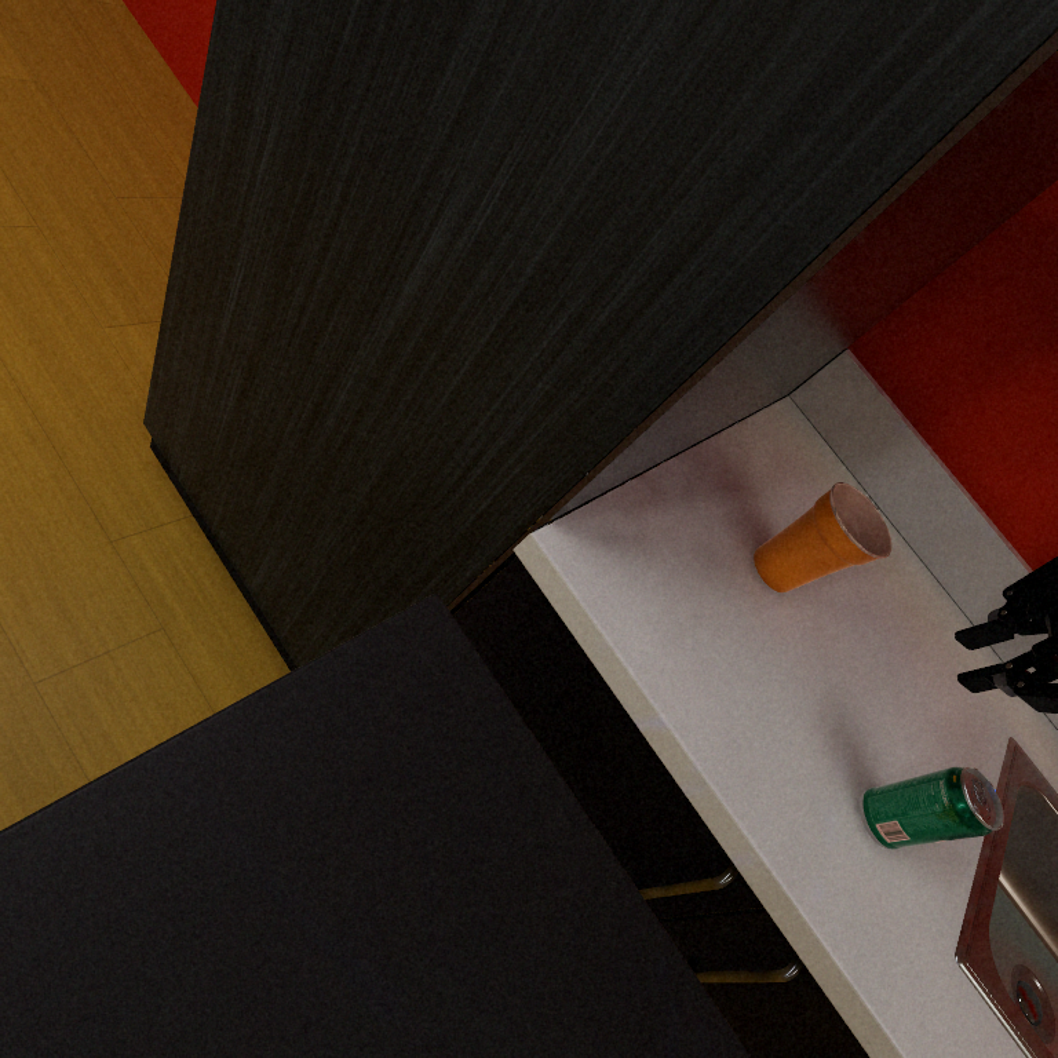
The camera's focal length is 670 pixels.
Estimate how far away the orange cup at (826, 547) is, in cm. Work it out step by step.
Actual size ~ 13.2 cm
Opposite edges: (776, 590), (875, 508)
Size in pixels = sqrt((875 - 776)**2 + (590 - 508)**2) = 129 px
Depth = focal length * actual size / size in pixels = 670 * 13.2 / 129 = 68.6 cm
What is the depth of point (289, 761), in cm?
39.1
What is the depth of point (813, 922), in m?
0.535
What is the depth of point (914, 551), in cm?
96.5
